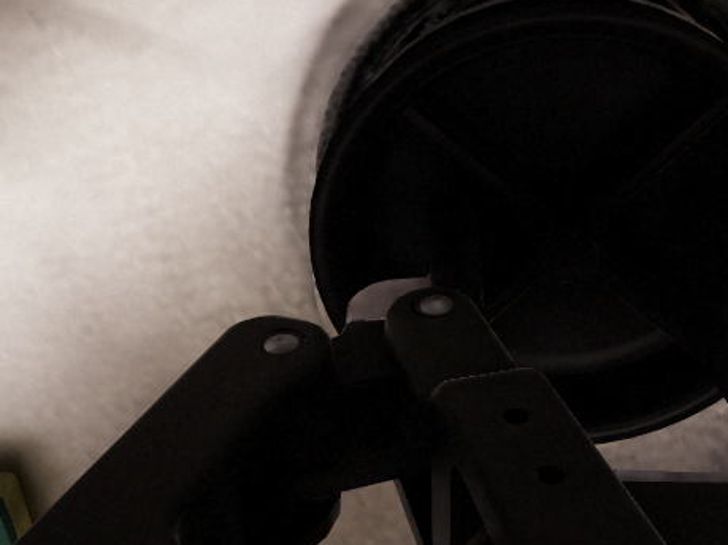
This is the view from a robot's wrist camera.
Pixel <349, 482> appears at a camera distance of 5 in.
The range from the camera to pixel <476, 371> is 4 in.
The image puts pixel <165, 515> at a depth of 3 in.
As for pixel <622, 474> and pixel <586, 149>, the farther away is pixel <586, 149>.
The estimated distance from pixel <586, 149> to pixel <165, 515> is 4 in.
